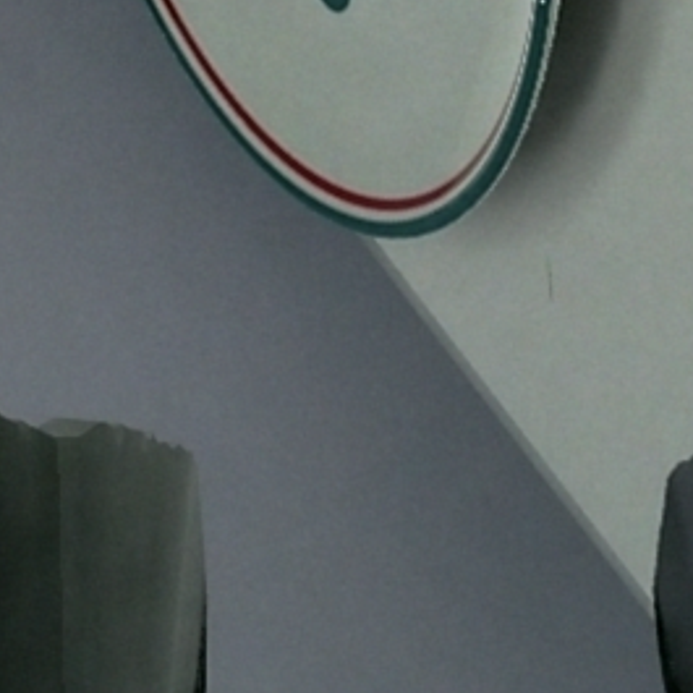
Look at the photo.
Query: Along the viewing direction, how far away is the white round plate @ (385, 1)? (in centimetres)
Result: Approximately 33.7cm.
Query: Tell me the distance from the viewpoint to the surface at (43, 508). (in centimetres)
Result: Approximately 5.3cm.
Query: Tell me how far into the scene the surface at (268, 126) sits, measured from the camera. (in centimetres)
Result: Approximately 38.1cm.
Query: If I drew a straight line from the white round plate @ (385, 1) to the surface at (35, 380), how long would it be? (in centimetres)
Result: Approximately 15.7cm.
